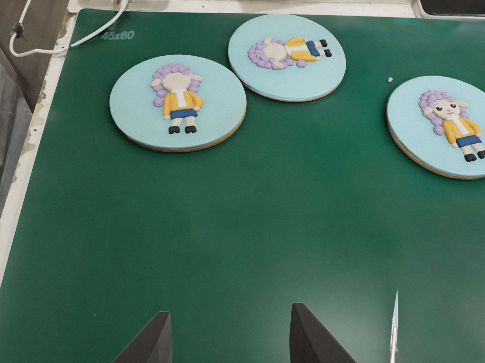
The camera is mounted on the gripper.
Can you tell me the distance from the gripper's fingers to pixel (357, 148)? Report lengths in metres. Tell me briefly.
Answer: Straight-line range from the fingertips to pixel (357, 148): 0.226 metres.
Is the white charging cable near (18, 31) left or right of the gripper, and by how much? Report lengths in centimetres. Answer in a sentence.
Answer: With respect to the gripper tips, the lateral displacement of the white charging cable near (18, 31) is 20.9 centimetres to the left.
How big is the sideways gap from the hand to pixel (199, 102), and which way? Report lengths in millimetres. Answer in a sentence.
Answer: Taken left-right from the claw, pixel (199, 102) is located 27 millimetres to the left.
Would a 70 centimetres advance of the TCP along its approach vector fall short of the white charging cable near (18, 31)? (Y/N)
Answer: N.
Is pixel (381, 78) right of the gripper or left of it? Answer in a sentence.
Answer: With the gripper as reference, pixel (381, 78) sits to the right.
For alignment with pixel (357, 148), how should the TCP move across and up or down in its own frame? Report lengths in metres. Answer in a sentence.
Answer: In the gripper's frame, pointing the fingers straight at pixel (357, 148) calls for a shift of 0.088 metres to the right and 0.031 metres down.
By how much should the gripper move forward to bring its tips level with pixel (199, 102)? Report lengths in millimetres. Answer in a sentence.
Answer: The forward offset of pixel (199, 102) from the gripper's fingertips along the approach axis is 222 millimetres.
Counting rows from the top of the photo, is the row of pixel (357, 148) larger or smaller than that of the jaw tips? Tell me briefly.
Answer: The row number is smaller for pixel (357, 148).
